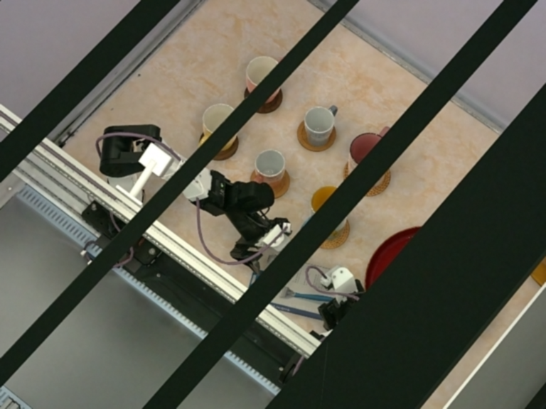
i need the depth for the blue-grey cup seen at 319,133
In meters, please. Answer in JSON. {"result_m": 4.4}
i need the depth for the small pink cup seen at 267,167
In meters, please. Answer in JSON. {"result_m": 4.4}
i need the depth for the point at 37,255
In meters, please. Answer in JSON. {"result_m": 4.3}
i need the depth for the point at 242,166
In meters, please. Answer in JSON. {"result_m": 4.4}
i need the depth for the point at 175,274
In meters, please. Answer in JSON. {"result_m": 4.3}
